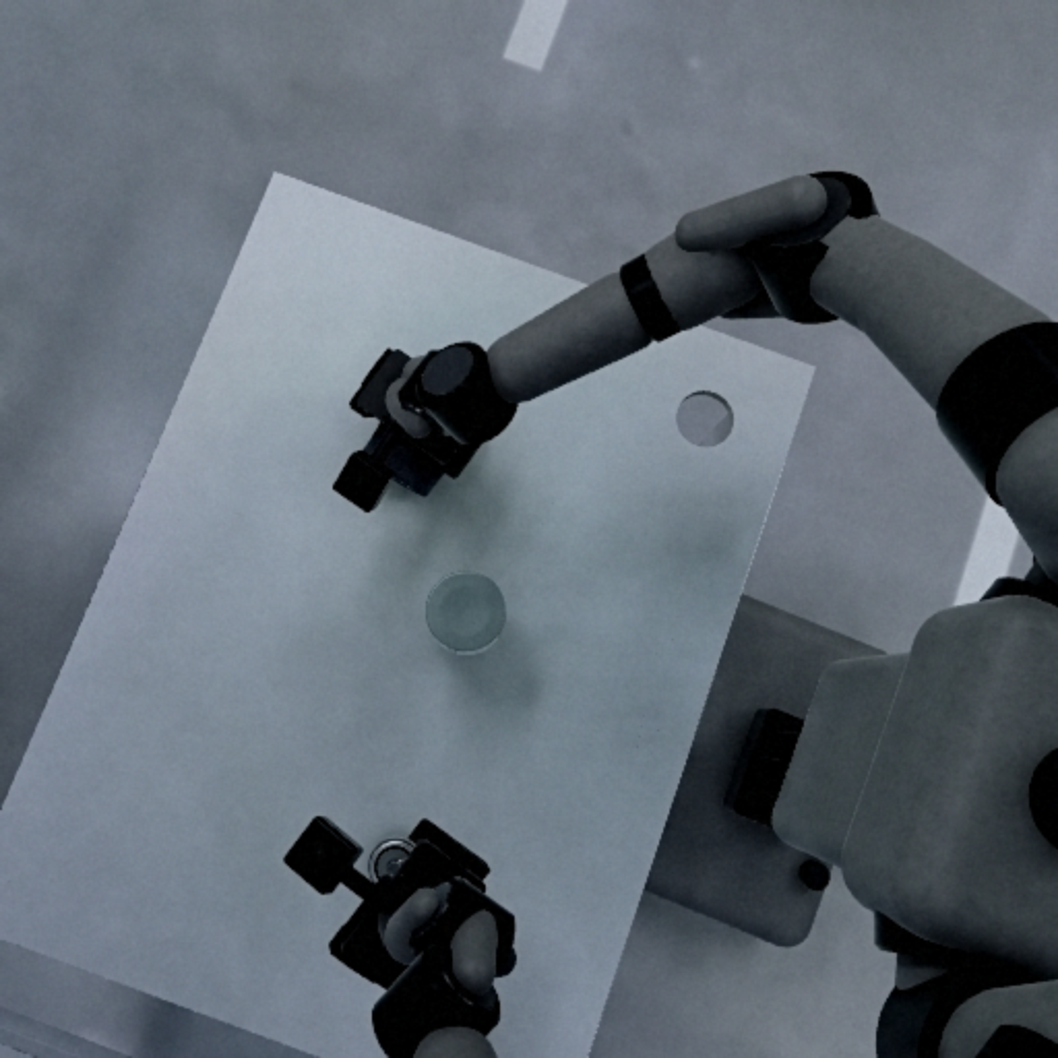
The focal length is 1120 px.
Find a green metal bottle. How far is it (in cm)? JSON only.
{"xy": [451, 616], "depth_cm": 99.4}
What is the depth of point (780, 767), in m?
1.441
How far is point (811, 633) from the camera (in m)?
1.713
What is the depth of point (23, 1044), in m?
1.141
